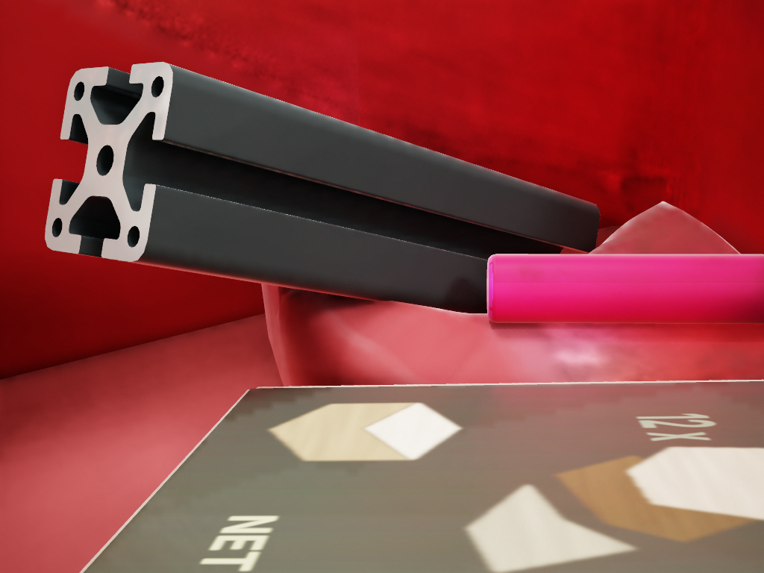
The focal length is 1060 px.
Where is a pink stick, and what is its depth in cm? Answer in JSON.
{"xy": [609, 300], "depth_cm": 24.9}
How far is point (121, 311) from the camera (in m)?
0.330
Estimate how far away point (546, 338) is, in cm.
25.4
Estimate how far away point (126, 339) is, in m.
0.334
